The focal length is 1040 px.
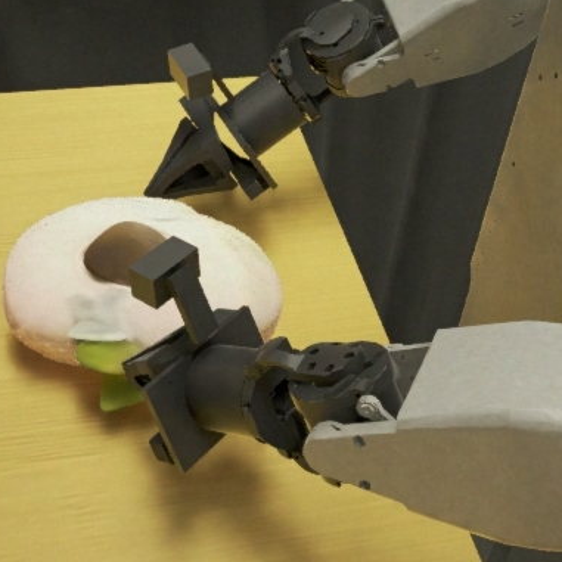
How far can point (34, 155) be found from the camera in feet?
3.42

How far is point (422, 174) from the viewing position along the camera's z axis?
1.60 meters

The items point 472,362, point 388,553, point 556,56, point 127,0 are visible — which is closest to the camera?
point 472,362

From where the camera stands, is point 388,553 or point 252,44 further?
point 252,44

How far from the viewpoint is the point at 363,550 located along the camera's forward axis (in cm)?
75.6

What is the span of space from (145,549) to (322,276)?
319 millimetres

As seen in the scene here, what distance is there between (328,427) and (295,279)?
37.8cm

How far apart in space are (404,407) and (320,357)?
69mm

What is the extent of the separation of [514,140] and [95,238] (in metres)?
0.33

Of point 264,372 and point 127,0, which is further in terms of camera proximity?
point 127,0

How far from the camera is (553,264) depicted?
29.10 inches

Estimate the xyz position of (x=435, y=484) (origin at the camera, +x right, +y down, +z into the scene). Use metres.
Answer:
(0.082, 0.107, 0.559)

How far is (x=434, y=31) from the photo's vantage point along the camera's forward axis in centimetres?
85.8

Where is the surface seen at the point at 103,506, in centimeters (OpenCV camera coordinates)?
(-12.9, 16.4, 76.0)

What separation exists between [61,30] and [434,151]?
0.58m

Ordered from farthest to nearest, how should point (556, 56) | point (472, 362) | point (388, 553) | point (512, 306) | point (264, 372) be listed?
point (512, 306)
point (388, 553)
point (556, 56)
point (264, 372)
point (472, 362)

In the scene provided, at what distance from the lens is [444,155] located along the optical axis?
156.5cm

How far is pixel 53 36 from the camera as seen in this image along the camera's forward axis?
1292 mm

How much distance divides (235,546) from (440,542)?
0.15 m

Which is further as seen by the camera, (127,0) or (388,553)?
(127,0)

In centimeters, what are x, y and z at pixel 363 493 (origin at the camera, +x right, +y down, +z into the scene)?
(6.2, 15.9, 79.1)

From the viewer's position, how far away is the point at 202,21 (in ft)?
4.30

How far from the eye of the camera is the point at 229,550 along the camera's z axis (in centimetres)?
74.5
